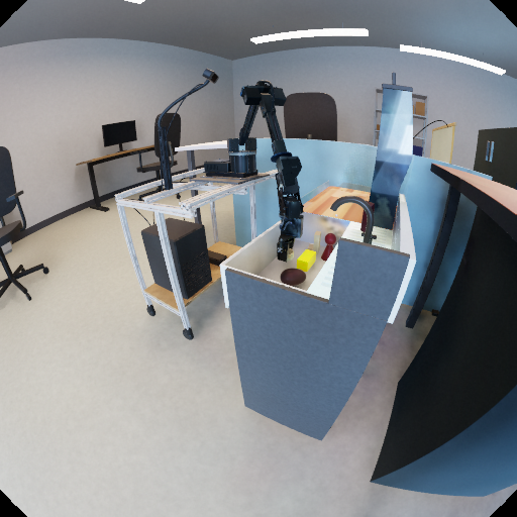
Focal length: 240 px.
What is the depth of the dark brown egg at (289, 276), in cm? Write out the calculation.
Actual size: about 5.6 cm
Edges: (279, 276), (305, 276)
Size in the image = 305 - 279 = 26 px
Distance from the camera = focal length * actual size / size in the image = 240 * 5.6 / 26 = 51.7 cm
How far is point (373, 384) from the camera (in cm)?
71.2
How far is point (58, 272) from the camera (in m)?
1.41
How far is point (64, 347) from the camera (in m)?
0.82
